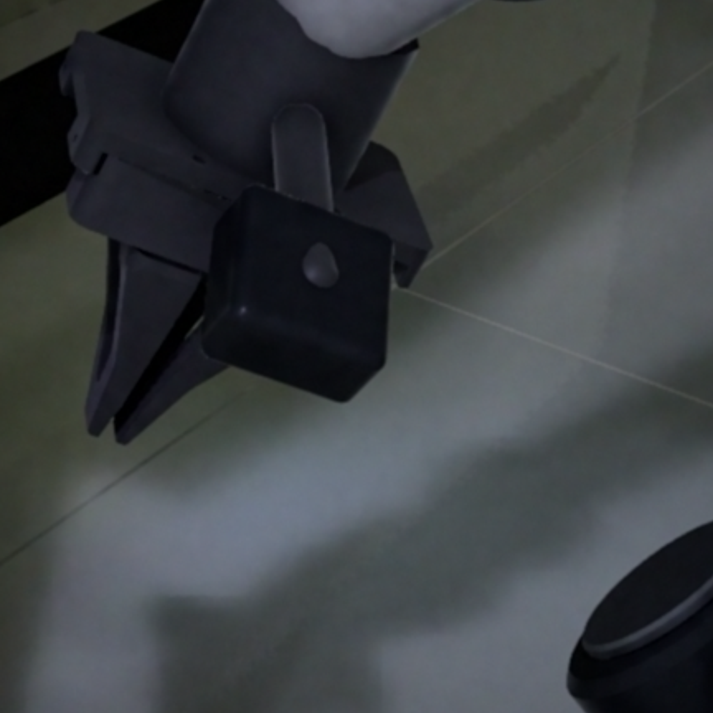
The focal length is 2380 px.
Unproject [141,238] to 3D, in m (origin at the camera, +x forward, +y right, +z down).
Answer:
(0.626, -0.057, -0.031)

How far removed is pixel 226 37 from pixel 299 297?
92 mm

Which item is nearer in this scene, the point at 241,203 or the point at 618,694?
the point at 618,694

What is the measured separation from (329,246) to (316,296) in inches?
0.63

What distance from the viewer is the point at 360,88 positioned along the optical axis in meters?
0.622

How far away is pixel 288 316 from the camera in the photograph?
1.837 ft

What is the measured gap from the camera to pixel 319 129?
2.012 feet

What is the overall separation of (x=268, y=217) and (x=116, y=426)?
0.468 feet

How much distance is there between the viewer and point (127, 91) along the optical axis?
0.640m

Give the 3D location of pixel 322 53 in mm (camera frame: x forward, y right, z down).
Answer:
(613, -9, -78)

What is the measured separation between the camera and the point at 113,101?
629mm

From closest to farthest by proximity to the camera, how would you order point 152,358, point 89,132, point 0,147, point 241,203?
point 241,203 → point 89,132 → point 152,358 → point 0,147

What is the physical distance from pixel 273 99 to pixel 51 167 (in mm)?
777

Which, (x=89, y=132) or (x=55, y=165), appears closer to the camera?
(x=89, y=132)

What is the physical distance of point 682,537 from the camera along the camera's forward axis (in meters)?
0.548

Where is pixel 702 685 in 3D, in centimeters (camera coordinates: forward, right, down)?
(50.2, 7.3, 6.9)

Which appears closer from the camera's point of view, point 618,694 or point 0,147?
point 618,694

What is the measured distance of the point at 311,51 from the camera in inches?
24.14

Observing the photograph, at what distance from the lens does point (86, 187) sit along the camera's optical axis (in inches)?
24.35

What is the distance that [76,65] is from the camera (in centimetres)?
64.6

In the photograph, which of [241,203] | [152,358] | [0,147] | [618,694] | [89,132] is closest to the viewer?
[618,694]

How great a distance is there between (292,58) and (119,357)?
0.335ft

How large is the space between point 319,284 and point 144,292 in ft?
0.275
